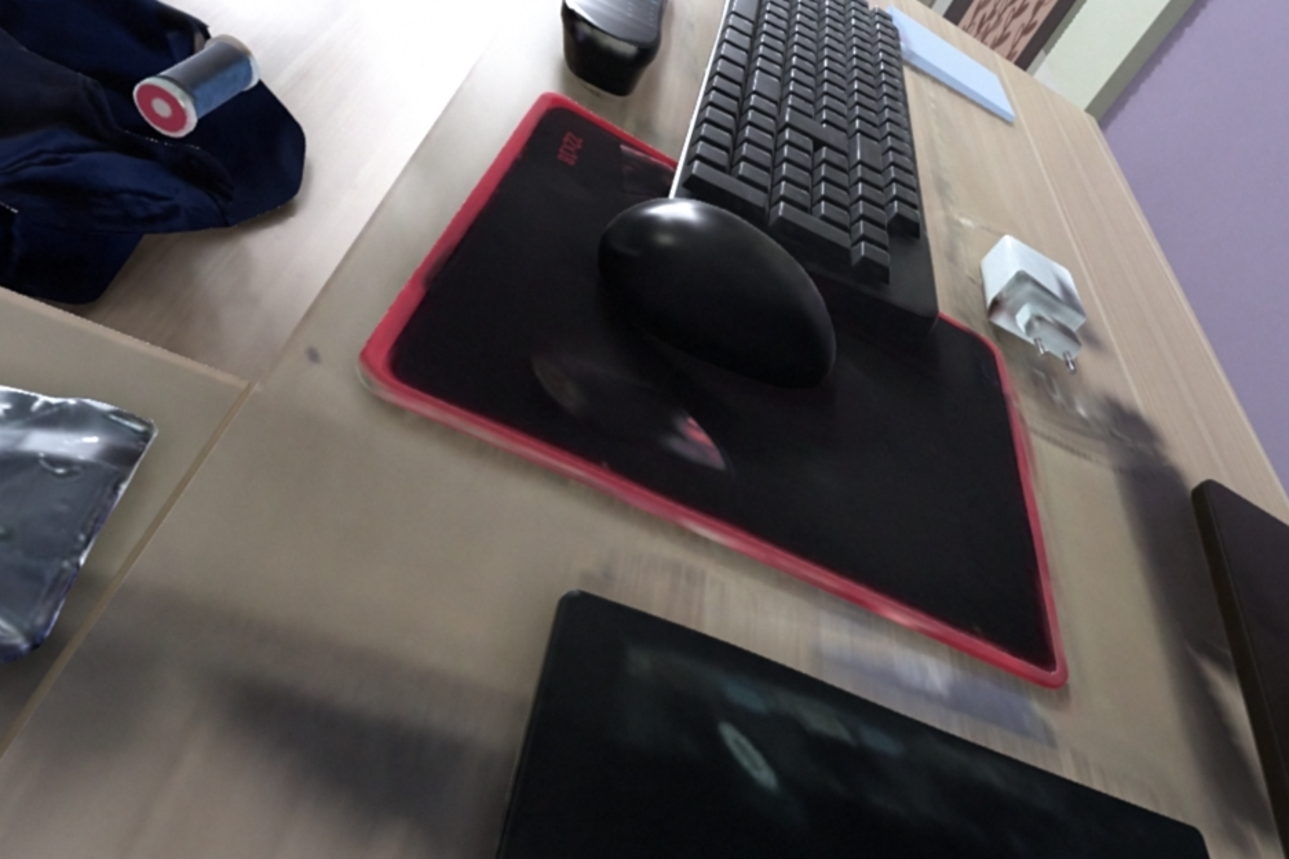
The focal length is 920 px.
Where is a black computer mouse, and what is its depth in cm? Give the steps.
Position in the image: (693, 278)
Edges: (604, 231), (835, 346)
Size in pixels = √((835 - 604)² + (346 - 231)²) = 258 px
True size ≈ 9.2 cm
Depth = focal length · true size / size in pixels = 920 · 9.2 / 258 = 32.8 cm
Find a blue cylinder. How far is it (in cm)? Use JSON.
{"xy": [163, 106], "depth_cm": 34.7}
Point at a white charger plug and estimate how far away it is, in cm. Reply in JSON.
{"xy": [1044, 314], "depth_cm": 46.5}
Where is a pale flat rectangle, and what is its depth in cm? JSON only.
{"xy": [915, 36], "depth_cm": 72.8}
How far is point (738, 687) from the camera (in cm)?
22.9
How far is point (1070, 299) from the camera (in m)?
0.48
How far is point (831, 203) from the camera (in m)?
0.41
